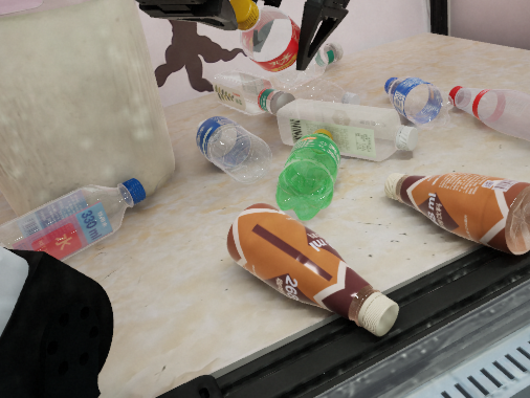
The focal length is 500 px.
The clear plastic bottle at [228, 141] measures 58 mm across.
Along the camera's viewing axis, the green plastic bottle at [297, 185] is 508 mm out.
